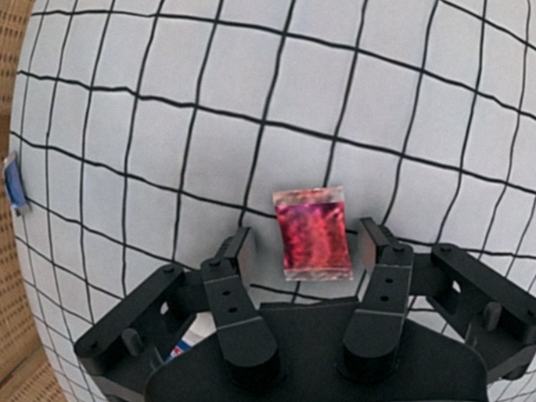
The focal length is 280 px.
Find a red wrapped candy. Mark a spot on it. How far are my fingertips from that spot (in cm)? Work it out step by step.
Where the fingertips would meet: at (306, 241), depth ≈ 14.8 cm
Red wrapped candy: at (307, 227), depth ≈ 13.8 cm
Forward = object depth − fingertip depth = 13.8 − 14.8 = -1.0 cm
Right of the fingertips ≈ 0.1 cm
Down from the fingertips ≈ -1.0 cm
Straight-line distance = √(forward² + right² + down²) = √((-1.0)² + 0.1² + (-1.0)²) = 1.4 cm
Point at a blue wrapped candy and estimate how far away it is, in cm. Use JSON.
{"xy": [9, 176], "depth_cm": 13.6}
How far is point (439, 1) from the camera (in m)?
0.13
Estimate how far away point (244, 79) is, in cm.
14.0
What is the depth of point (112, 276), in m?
0.15
